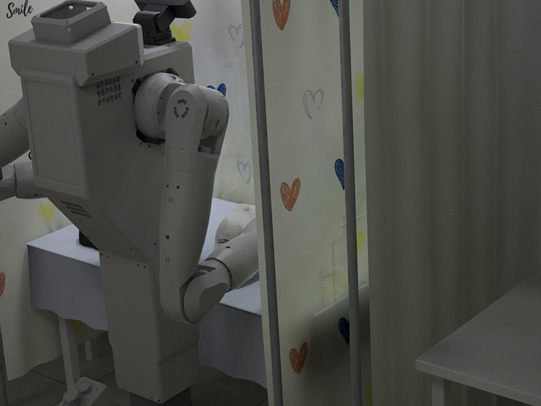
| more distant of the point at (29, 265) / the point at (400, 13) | The point at (29, 265). |
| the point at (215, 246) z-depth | 3.23 m. |
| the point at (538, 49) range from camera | 2.92 m. |
